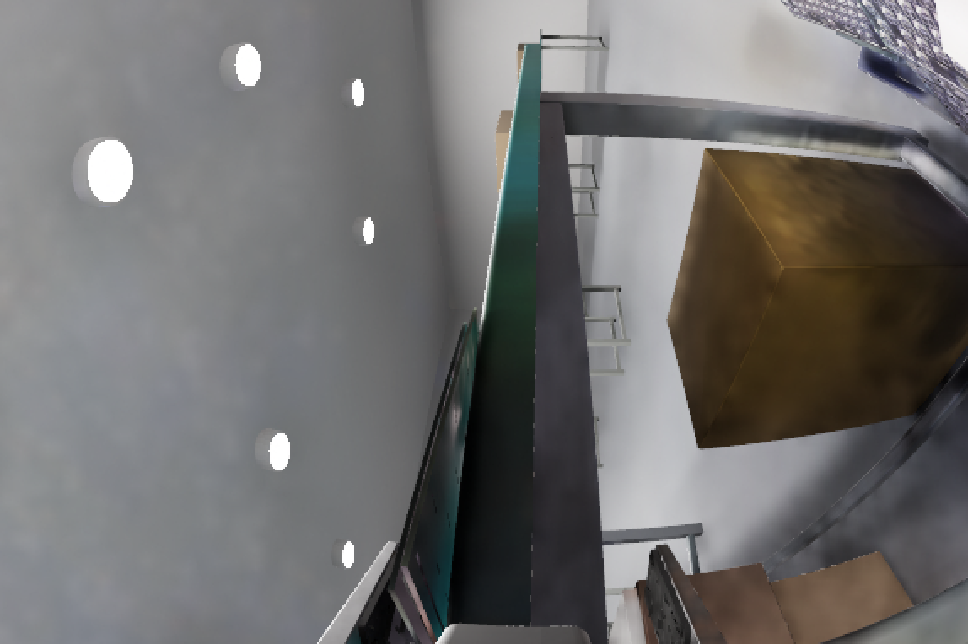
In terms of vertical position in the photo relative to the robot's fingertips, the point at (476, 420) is further up.
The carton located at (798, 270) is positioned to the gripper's right.
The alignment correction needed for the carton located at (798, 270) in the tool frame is 282 mm right and 104 mm up.
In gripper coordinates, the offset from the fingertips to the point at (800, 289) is 295 mm right, 83 mm up and 326 mm forward.
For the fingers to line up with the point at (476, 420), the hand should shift 18 mm left.
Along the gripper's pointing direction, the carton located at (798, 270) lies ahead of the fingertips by 309 mm.
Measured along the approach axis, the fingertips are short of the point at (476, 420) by 26 mm.
